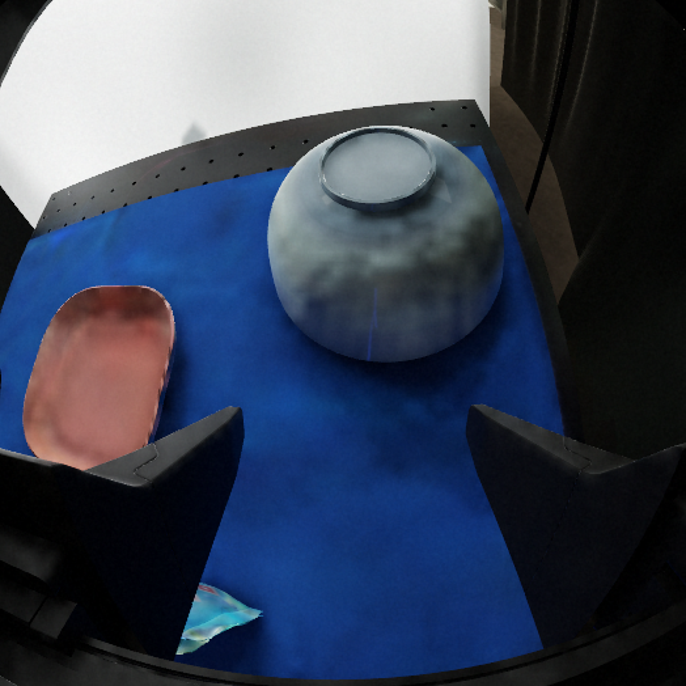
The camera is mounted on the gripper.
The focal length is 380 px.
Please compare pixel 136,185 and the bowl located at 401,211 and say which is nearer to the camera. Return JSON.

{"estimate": "bowl located at 401,211"}

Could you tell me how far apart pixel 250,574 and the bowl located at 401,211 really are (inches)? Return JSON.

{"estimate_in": 7.7}

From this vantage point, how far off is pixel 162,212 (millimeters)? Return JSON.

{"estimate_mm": 287}

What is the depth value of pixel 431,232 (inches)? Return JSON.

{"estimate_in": 6.3}

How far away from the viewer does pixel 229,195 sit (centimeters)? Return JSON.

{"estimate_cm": 27.9}

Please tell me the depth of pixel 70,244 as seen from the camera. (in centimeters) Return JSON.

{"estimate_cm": 30.0}

